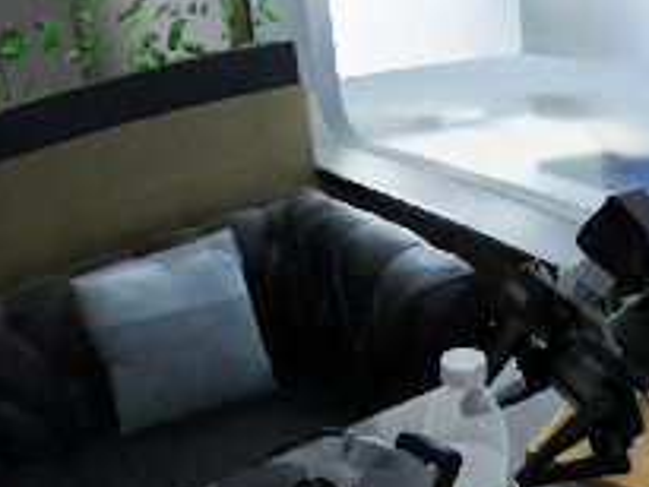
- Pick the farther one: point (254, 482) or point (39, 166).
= point (39, 166)
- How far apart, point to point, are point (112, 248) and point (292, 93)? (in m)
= 0.62
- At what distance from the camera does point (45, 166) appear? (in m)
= 1.54
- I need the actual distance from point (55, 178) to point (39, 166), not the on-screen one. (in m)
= 0.05
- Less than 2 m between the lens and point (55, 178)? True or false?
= true
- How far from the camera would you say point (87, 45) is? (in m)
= 1.62
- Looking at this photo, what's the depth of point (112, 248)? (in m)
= 1.67
